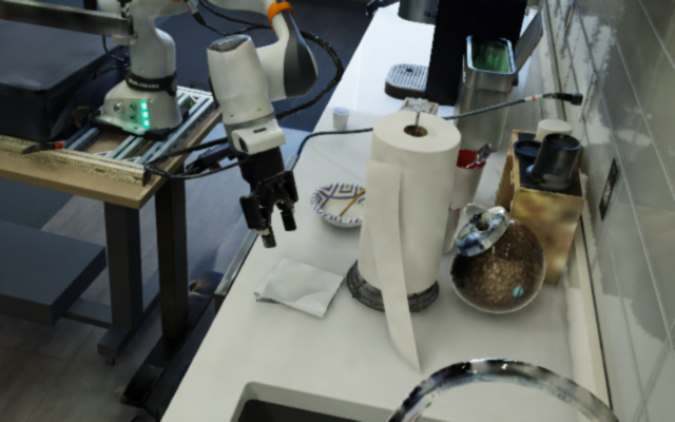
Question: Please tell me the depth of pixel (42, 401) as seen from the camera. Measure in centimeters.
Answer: 218

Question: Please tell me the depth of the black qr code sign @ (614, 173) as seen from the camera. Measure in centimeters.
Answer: 122

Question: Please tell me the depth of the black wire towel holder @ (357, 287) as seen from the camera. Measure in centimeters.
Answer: 132

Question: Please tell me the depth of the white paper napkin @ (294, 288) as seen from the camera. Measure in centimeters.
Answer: 133

